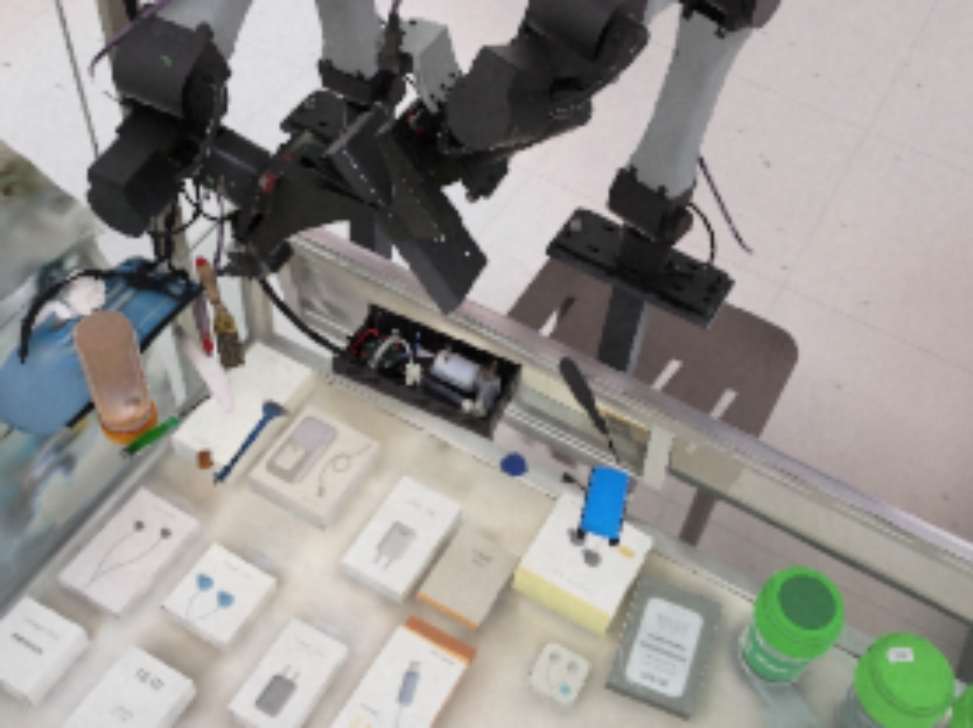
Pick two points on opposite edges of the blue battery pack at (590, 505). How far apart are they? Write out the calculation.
True span ≈ 7.2 cm
Edge pixels: (585, 534), (599, 466)
Apparent span = sqrt((599 - 585)^2 + (534 - 466)^2) = 69 px
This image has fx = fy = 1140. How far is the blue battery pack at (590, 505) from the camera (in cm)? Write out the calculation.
Distance from the camera = focal length * true span / apparent span = 1140 * 7.2 / 69 = 119.0 cm
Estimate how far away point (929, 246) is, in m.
2.509
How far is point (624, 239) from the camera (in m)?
1.275
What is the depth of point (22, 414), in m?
1.078
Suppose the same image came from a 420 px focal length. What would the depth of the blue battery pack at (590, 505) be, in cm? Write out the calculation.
Distance from the camera = focal length * true span / apparent span = 420 * 7.2 / 69 = 43.8 cm
